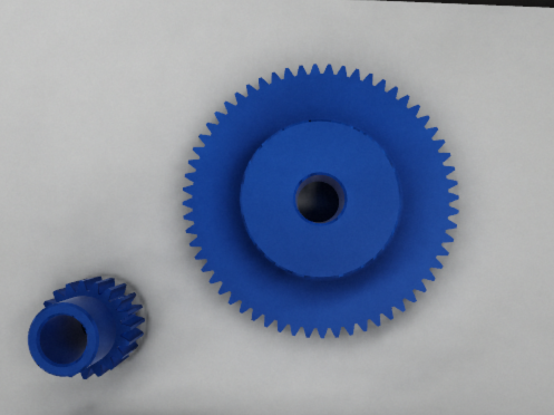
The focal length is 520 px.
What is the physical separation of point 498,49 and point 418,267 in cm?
5.7

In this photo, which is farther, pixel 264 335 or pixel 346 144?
pixel 264 335

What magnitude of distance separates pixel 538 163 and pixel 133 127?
3.95 inches

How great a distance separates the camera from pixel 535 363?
0.125 metres

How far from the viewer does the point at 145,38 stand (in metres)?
0.132

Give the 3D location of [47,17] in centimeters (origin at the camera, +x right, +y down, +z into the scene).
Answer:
(-5.9, -4.9, 13.4)

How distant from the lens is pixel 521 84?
0.126 meters

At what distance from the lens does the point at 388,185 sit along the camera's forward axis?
0.353 feet

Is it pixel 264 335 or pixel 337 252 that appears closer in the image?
pixel 337 252

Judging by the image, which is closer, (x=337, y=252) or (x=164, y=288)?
(x=337, y=252)

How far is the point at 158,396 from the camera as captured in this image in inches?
5.12

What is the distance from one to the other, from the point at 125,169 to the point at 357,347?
73mm

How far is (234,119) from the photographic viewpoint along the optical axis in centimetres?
12.0

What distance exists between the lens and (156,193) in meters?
0.131

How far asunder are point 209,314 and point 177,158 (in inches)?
1.55

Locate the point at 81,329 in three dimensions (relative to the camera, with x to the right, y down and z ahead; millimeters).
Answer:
(-49, 31, 131)

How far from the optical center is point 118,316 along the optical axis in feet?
0.395

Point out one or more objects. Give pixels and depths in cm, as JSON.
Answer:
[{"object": "blue toothed disc", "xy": [410, 181], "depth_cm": 11.8}]
